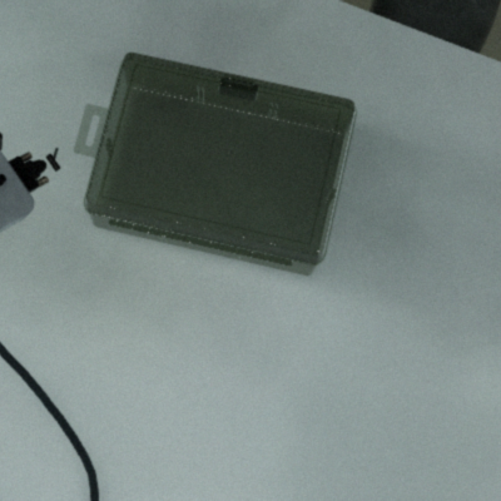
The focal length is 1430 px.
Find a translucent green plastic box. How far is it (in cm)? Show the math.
Position in the image: (246, 160)
Edges: (79, 132), (340, 190)
Apparent size = sqrt((340 - 79)^2 + (190 - 132)^2) = 267 px
Physical size: about 18.0 cm
Depth = focal length * physical size / apparent size = 1430 * 18.0 / 267 = 96.4 cm
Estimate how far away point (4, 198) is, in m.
0.83
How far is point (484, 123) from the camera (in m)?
1.00
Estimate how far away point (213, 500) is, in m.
0.94
